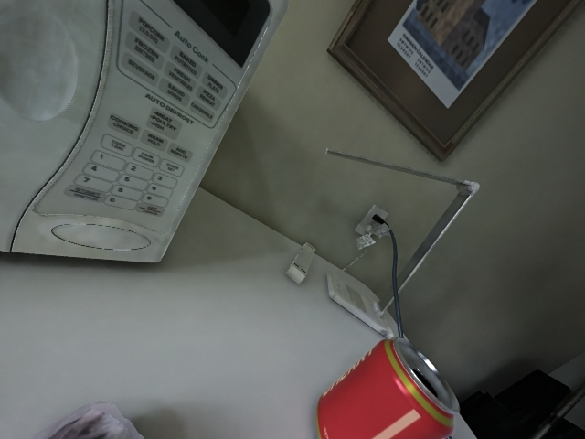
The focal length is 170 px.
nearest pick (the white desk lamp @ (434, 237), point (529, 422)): white desk lamp @ (434, 237)
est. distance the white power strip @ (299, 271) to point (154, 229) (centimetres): 26.9
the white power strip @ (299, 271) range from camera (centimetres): 36.9
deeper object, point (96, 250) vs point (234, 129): point (234, 129)
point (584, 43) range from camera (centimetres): 46.1
